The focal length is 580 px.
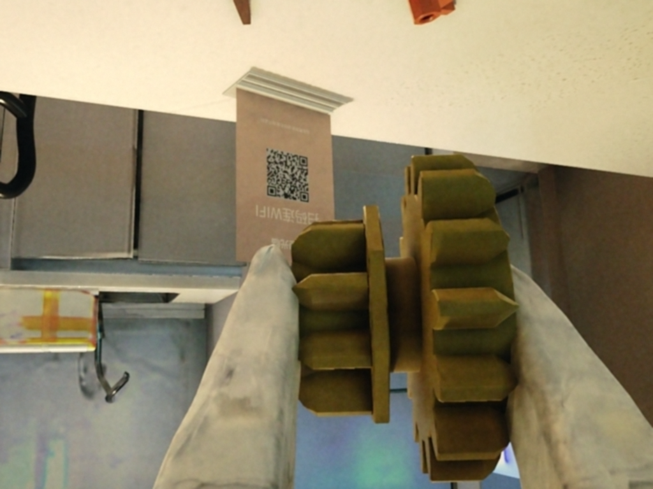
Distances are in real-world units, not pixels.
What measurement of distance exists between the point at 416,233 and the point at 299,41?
364 mm

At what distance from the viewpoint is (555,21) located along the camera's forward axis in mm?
428

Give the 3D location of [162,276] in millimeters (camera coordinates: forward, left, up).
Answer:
(1735, 488, -96)

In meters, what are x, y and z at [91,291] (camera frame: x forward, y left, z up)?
(1.676, 0.675, -0.136)

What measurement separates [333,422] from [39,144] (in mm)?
1183

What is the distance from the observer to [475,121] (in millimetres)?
601

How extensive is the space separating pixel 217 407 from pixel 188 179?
5.840 feet

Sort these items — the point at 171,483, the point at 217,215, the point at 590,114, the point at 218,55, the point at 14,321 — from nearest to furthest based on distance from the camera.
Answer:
1. the point at 171,483
2. the point at 218,55
3. the point at 590,114
4. the point at 14,321
5. the point at 217,215

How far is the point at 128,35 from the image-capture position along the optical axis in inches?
16.86

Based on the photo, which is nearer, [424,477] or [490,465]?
[490,465]

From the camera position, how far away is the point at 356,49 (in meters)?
0.457

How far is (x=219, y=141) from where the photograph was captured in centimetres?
186.8

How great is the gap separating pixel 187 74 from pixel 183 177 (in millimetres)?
1349

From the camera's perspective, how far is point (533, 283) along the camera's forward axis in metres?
0.108

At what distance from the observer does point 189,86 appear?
1.669ft

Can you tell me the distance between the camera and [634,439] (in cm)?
7.6

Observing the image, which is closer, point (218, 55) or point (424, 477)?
point (218, 55)
